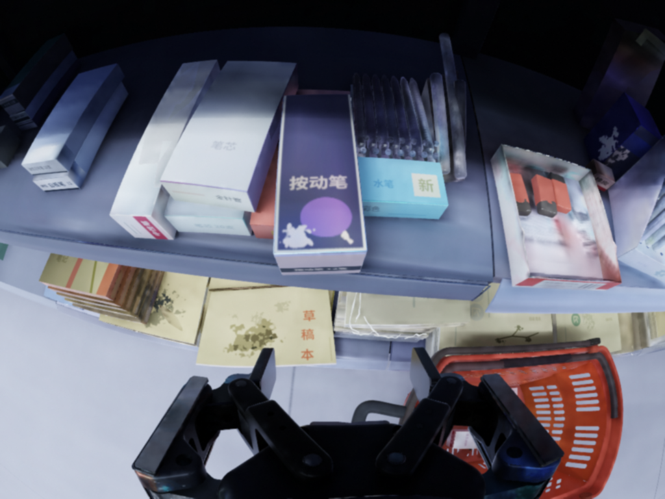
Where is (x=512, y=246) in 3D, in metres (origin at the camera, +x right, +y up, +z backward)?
(0.155, 0.003, -0.236)

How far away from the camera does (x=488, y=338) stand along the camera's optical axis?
50.5cm

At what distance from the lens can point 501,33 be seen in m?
0.32

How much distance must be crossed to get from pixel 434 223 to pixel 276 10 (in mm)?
364

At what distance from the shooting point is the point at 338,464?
82 millimetres

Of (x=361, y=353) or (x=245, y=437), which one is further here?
(x=361, y=353)

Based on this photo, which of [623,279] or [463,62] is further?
[463,62]

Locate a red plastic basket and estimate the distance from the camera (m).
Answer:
[608, 445], 0.358 m

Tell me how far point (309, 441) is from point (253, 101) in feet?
0.75

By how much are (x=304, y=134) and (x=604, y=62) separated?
39.3cm

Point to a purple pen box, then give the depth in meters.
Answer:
(326, 213), 0.178 meters

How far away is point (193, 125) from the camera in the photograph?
0.687 feet

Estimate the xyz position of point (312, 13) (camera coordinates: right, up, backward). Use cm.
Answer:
(-2.8, 32.9, -34.4)

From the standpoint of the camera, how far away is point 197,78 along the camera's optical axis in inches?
10.03

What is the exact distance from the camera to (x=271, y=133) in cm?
21.6

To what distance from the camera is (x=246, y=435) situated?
0.11m

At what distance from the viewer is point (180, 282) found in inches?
23.95

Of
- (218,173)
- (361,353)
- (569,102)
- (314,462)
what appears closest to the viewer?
(314,462)

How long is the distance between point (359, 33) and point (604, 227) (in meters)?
0.40
